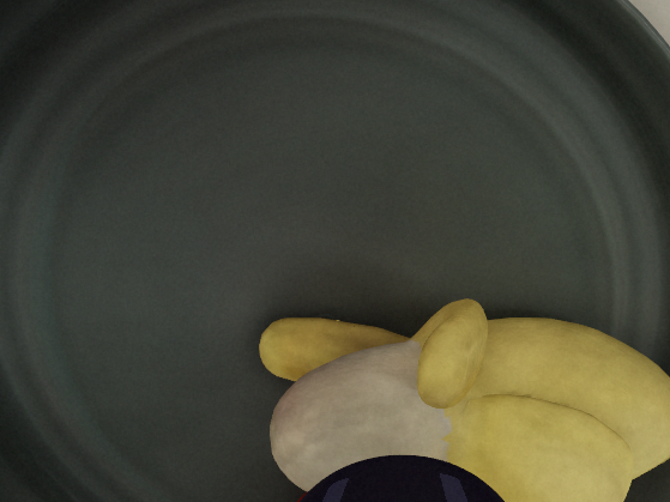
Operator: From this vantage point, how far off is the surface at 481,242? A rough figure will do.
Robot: 24 cm
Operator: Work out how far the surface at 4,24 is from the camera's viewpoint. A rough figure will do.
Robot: 21 cm
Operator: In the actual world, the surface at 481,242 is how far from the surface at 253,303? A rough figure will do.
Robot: 7 cm
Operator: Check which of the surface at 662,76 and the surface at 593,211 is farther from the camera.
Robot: the surface at 593,211
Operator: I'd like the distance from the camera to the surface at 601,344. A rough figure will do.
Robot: 21 cm
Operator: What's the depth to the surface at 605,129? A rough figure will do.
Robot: 22 cm
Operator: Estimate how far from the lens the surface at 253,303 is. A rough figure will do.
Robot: 25 cm
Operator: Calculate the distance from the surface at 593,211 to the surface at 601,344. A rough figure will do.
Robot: 4 cm
